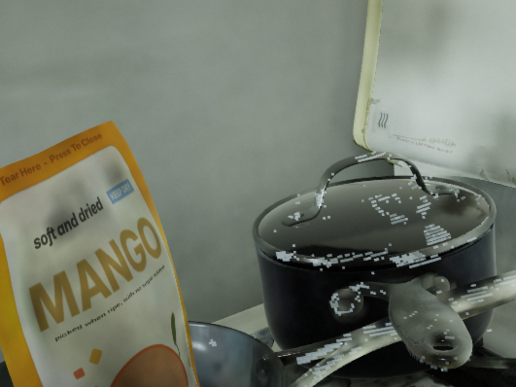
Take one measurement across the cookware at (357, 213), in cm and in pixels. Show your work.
True span ≈ 16.8 cm
Edge pixels: (251, 228), (488, 195)
Span in the image = sqrt((488 - 251)^2 + (228 - 195)^2) = 239 px
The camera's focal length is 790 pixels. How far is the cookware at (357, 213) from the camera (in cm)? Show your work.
Distance = focal length * true span / span in the image = 790 * 16.8 / 239 = 55.5 cm
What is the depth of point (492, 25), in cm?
56.8
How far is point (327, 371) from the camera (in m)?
0.45
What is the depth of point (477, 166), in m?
0.59
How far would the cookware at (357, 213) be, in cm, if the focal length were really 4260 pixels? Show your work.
Distance = focal length * true span / span in the image = 4260 * 16.8 / 239 = 299.4 cm
